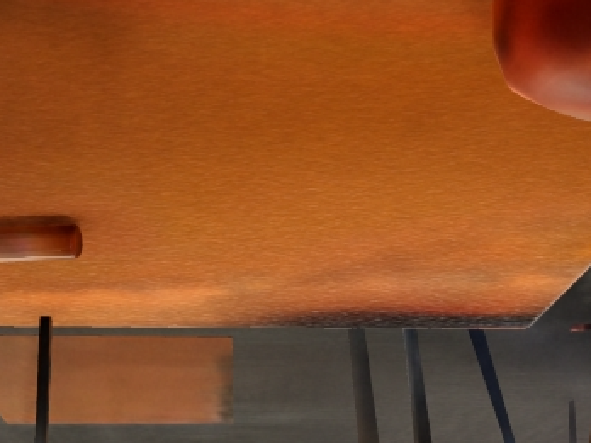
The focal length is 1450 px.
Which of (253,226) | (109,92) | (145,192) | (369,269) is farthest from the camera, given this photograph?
(369,269)

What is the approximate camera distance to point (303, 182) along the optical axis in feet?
1.008

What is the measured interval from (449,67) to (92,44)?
0.060m

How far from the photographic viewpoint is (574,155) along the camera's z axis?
29.1cm

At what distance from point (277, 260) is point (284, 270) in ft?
0.033

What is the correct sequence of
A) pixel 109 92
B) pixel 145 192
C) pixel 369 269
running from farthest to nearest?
pixel 369 269 > pixel 145 192 > pixel 109 92

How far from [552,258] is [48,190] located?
13.1cm

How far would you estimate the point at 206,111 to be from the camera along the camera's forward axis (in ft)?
0.877

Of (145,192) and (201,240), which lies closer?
(145,192)

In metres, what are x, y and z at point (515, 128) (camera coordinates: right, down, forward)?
(0.042, -0.018, 0.276)

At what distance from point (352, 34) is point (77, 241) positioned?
12.0cm

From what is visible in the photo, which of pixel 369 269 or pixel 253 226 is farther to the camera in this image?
pixel 369 269

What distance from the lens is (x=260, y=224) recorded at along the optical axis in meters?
0.337

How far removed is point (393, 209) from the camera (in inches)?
12.83

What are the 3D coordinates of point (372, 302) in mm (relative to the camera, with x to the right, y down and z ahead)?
(22, 23, 412)

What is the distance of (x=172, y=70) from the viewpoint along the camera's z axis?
24.9 centimetres

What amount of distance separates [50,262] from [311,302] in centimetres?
8.0

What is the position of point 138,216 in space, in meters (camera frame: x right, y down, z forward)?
(-0.035, -0.001, 0.330)

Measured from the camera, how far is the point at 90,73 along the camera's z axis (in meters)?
0.251

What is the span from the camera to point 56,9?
0.742ft

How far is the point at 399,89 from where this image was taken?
257mm
